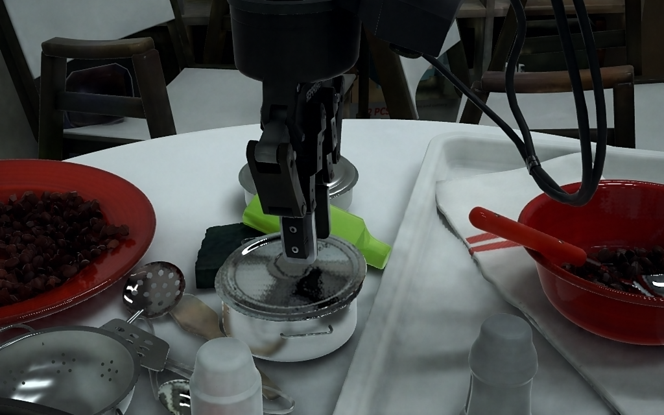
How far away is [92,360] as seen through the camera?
23.49 inches

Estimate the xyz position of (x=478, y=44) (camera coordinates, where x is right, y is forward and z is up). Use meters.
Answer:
(0.345, 2.277, 0.383)

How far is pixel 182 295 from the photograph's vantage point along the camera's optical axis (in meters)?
0.675

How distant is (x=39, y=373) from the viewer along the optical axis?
23.32 inches

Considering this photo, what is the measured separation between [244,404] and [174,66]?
207.9cm

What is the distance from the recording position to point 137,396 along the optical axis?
1.971 feet

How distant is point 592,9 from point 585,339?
1.727m

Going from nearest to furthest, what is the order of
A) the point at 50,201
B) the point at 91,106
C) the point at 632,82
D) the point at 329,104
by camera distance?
the point at 329,104 → the point at 50,201 → the point at 632,82 → the point at 91,106

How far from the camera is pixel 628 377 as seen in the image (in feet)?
1.971

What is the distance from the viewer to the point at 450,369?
616 millimetres

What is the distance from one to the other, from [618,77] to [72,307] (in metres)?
0.979

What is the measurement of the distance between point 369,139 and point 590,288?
39.1 centimetres

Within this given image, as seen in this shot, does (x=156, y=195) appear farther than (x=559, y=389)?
Yes

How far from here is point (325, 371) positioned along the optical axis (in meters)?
0.623

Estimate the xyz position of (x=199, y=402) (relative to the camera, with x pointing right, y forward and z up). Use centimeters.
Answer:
(-7.2, 52.4, -10.5)

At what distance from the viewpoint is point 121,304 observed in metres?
0.691

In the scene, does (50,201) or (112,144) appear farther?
(112,144)
